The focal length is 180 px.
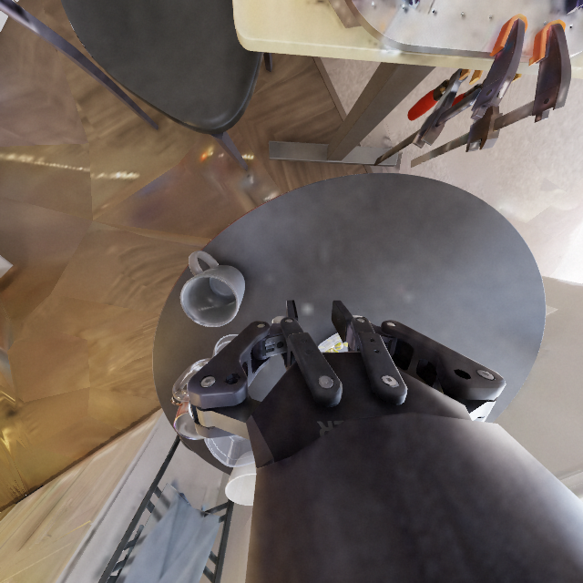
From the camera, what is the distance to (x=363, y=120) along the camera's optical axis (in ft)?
1.881

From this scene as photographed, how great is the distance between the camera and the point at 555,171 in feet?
3.406

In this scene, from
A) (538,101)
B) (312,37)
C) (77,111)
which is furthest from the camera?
(77,111)

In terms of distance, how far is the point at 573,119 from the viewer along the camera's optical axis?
957 millimetres

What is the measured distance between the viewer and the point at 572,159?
102.2cm

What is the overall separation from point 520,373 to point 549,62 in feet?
2.307

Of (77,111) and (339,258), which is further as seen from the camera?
(77,111)

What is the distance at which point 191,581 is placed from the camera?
75.4 cm

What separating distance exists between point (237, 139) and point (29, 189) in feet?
3.575

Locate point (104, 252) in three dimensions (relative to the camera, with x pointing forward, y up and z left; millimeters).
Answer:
(1055, 223, 1078)

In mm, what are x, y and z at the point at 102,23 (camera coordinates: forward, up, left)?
(443, 649, 457)

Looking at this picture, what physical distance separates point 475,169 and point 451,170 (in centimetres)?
14.1

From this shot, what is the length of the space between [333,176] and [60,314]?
187.5 cm

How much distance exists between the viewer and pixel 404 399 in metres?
0.069

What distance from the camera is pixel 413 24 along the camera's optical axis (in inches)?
9.47

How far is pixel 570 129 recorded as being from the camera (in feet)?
3.188

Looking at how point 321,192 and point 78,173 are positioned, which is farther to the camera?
point 78,173
